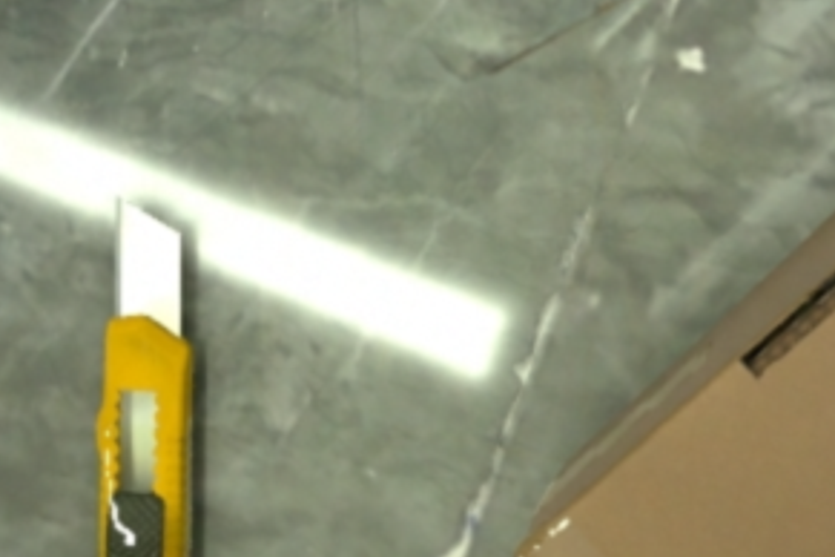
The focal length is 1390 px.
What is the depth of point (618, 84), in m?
0.327
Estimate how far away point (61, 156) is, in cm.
36.1
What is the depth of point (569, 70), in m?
0.329
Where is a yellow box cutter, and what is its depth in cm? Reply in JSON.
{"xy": [147, 469], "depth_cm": 34.7}
